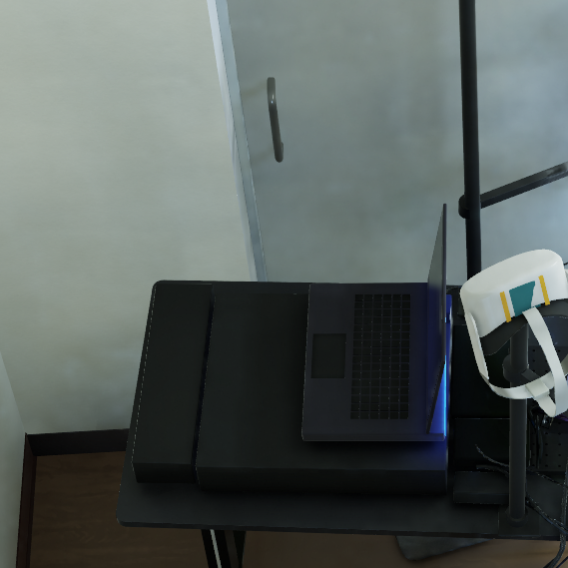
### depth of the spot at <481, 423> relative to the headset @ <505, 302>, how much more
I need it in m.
approximately 0.69 metres

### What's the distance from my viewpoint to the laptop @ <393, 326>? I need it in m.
approximately 4.38 metres

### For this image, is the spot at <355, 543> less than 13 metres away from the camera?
yes

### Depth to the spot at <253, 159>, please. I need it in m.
approximately 4.83 metres

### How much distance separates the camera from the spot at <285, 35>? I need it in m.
approximately 4.54 metres

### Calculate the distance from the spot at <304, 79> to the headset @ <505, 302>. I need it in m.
approximately 1.14 metres

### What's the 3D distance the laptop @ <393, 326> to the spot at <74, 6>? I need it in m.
approximately 0.89 metres

